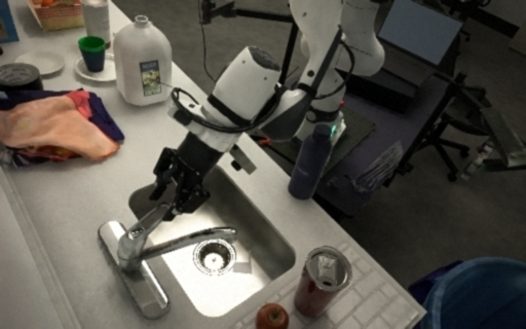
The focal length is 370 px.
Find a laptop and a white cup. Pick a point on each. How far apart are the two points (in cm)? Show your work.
Laptop: at (409, 44), depth ≈ 179.0 cm
White cup: at (96, 24), depth ≈ 126.1 cm
Offset in the image plane ≈ 127.1 cm
Depth offset = 179.0 - 126.1 = 52.9 cm
Total distance = sqrt(offset in the image plane^2 + depth offset^2) = sqrt(127.1^2 + 52.9^2) = 137.7 cm
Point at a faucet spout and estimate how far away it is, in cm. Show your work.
Location: (199, 236)
Edges: (119, 261), (237, 233)
Size in the image = sqrt((237 - 119)^2 + (261 - 233)^2) = 121 px
True size ≈ 24.0 cm
Depth = focal length * true size / size in the image = 370 * 24.0 / 121 = 73.4 cm
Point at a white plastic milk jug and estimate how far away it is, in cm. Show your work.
Location: (142, 57)
Edges: (142, 15), (142, 105)
Size in the image = 105 - 15 = 90 px
True size ≈ 25.8 cm
Depth = focal length * true size / size in the image = 370 * 25.8 / 90 = 106.1 cm
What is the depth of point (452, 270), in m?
0.959
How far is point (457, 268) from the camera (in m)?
0.966
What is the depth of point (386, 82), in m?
1.610
